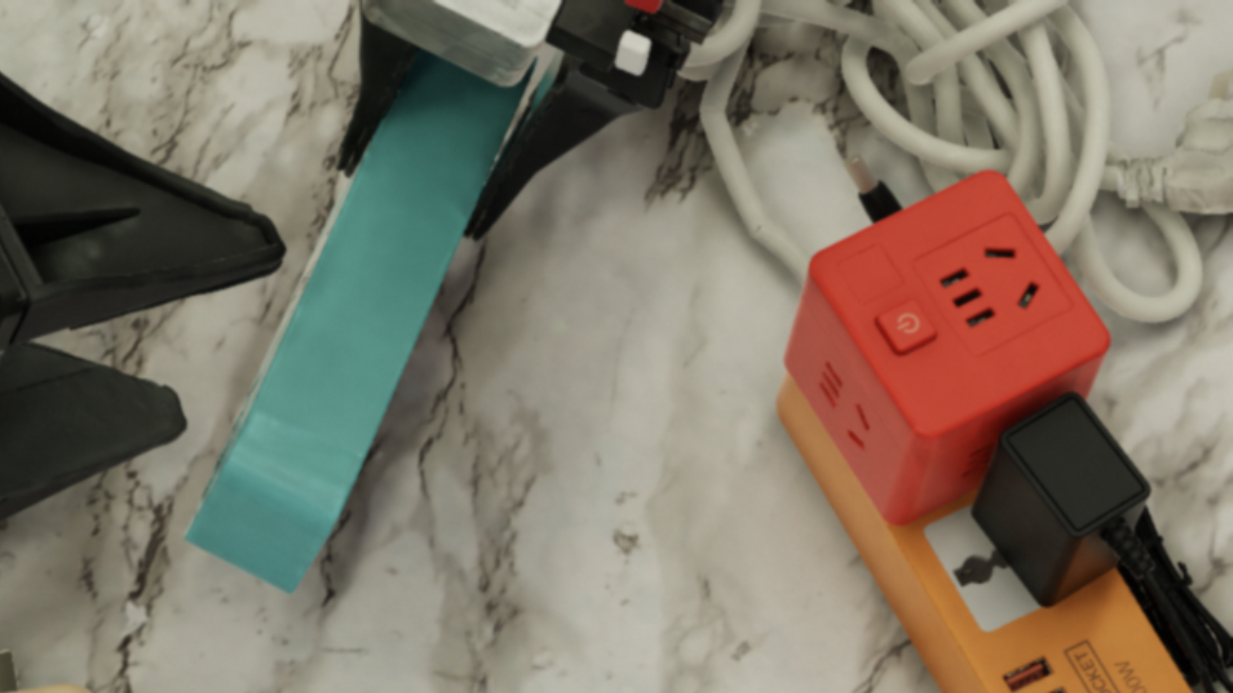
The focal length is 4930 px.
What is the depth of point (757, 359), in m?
1.358
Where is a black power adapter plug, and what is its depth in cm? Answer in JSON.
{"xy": [1054, 481], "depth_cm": 125.9}
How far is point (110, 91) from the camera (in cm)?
138.0
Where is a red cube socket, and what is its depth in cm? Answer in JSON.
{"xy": [910, 305], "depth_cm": 126.3}
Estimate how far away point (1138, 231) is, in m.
1.380
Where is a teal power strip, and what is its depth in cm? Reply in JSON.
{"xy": [438, 151], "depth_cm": 126.8}
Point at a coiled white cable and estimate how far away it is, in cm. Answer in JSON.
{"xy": [1038, 79], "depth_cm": 134.0}
